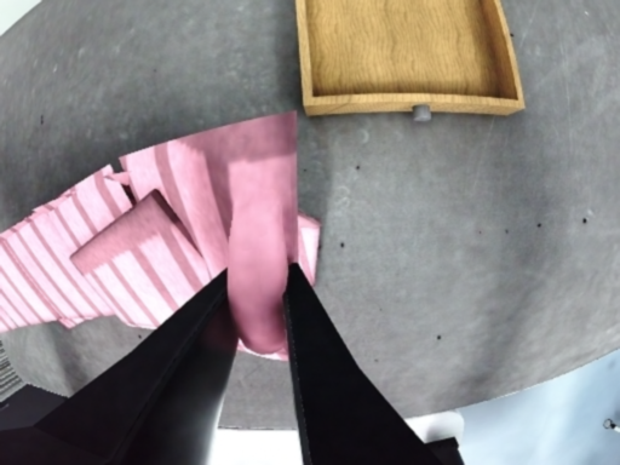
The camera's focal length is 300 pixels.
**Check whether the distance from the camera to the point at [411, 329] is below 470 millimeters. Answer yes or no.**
Yes.

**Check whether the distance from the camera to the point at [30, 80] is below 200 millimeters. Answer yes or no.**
No.

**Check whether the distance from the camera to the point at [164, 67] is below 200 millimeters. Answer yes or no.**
No.

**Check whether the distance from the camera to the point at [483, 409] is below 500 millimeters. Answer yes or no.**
No.

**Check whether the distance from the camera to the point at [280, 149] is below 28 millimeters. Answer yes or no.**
No.

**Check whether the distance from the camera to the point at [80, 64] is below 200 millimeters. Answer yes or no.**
No.

